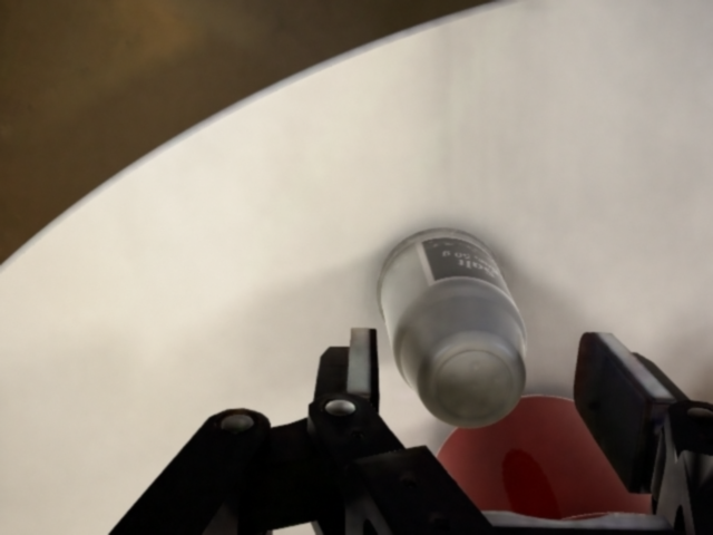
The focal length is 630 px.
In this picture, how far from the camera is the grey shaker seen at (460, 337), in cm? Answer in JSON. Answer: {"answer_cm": 15.7}
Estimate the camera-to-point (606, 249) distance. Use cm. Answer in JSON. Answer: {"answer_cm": 22.4}
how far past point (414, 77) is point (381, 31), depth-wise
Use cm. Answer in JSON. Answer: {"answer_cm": 68.4}
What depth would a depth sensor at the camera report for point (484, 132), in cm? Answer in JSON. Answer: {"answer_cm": 21.2}
